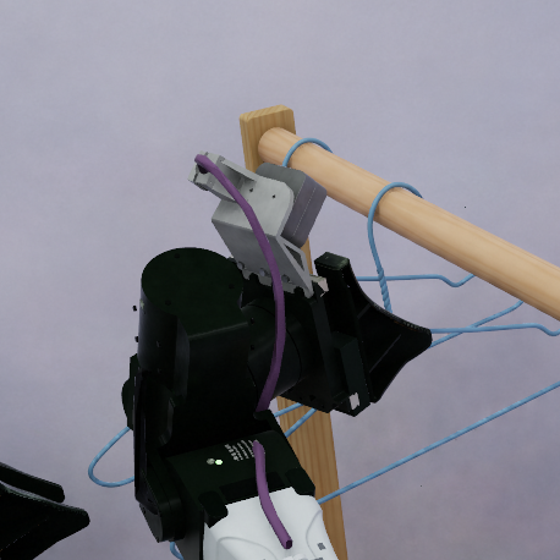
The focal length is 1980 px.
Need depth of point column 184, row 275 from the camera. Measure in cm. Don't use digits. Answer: One hundred ten centimetres
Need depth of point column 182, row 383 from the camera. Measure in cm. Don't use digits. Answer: One hundred ten centimetres
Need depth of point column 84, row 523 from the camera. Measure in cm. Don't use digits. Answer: One hundred forty-one centimetres
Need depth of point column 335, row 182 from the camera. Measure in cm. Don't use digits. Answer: One hundred thirty-nine centimetres
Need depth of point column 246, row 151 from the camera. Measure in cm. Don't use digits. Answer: One hundred forty-nine centimetres
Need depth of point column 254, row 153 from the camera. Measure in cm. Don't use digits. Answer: One hundred forty-nine centimetres
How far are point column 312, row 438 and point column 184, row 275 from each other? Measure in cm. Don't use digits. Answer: Fifty-two centimetres
